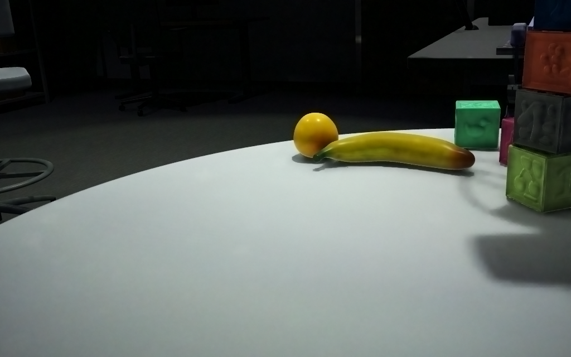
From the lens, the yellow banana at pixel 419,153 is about 694 millimetres away.
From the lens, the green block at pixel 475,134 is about 764 millimetres away.
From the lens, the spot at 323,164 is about 739 millimetres away.
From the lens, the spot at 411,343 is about 361 millimetres away.
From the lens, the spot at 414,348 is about 355 millimetres away.
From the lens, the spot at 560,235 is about 501 millimetres away.
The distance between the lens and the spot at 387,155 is 716 millimetres.
